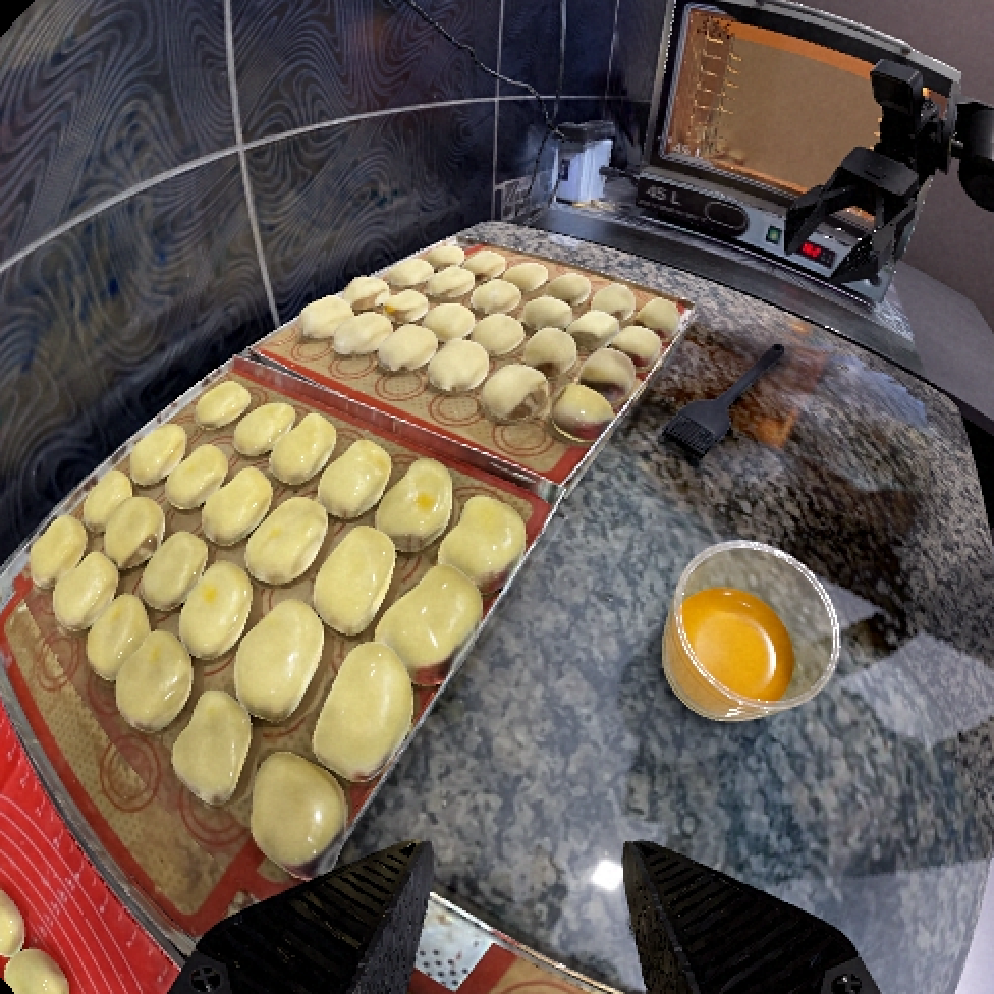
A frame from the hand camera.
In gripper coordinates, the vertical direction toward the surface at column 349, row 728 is down.
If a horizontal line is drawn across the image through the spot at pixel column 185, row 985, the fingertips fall above it.
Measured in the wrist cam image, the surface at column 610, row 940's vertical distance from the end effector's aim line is 13.1 centimetres down.
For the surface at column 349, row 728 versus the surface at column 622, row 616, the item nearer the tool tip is the surface at column 349, row 728.
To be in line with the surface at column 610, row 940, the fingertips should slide 3.6 centimetres to the right.
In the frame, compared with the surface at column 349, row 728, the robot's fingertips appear lower.
